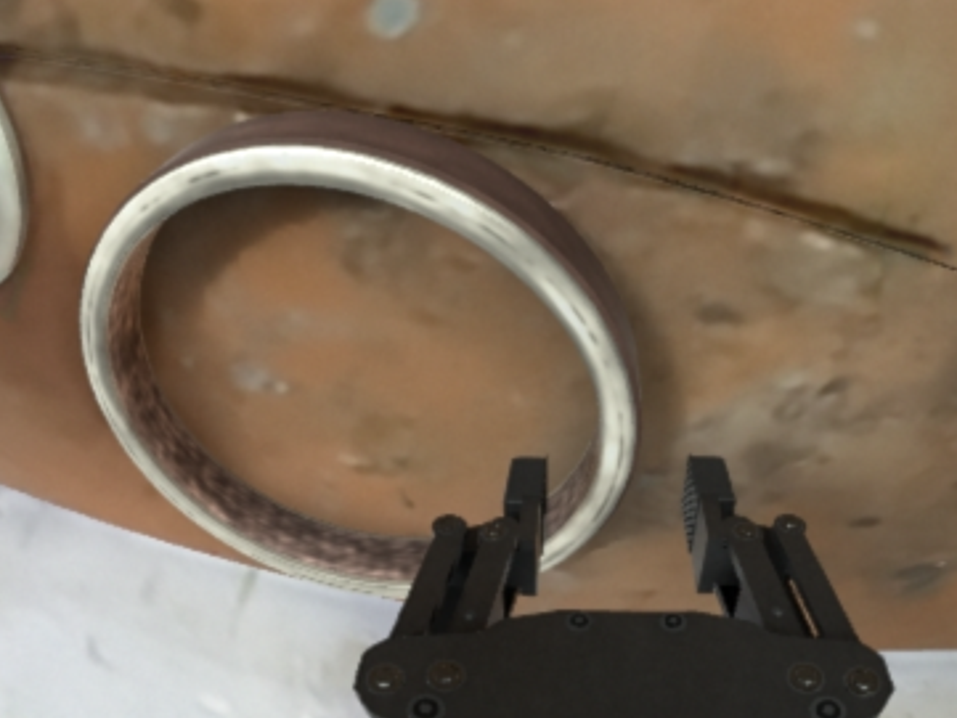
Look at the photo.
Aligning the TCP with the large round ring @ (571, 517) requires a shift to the left.
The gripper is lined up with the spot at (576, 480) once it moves 1.0 cm to the left and 2.5 cm down.
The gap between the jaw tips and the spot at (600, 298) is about 4.6 cm.
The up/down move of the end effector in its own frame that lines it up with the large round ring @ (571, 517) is 3.0 cm down.
